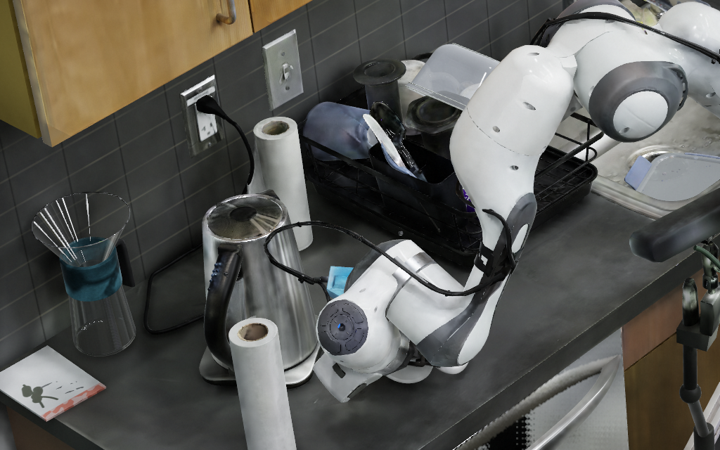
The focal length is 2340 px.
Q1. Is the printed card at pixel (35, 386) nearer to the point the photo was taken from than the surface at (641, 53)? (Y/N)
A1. N

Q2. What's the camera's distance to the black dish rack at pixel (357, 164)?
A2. The black dish rack at pixel (357, 164) lies at roughly 3.52 m from the camera.

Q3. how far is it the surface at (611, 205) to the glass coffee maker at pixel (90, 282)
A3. The surface at (611, 205) and the glass coffee maker at pixel (90, 282) sit about 0.81 m from each other.

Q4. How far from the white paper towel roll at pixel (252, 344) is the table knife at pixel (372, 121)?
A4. In the real scene, the table knife at pixel (372, 121) and the white paper towel roll at pixel (252, 344) are separated by 0.53 m, point to point.

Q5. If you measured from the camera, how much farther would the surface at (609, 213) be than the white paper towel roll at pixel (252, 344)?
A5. The depth of the surface at (609, 213) exceeds that of the white paper towel roll at pixel (252, 344) by 0.53 m.

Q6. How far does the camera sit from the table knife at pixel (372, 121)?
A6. The distance between the lens and the table knife at pixel (372, 121) is 3.44 m.

